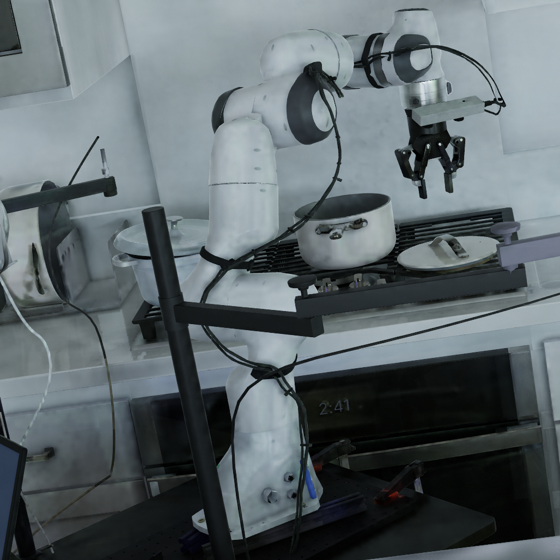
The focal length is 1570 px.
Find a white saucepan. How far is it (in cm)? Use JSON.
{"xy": [364, 225], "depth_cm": 306.4}
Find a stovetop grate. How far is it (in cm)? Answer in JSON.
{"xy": [409, 229], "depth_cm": 335.4}
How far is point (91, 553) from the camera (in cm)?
260.8
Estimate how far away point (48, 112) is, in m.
3.45
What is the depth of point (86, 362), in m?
2.96
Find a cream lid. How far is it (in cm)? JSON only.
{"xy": [432, 253], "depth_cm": 305.3}
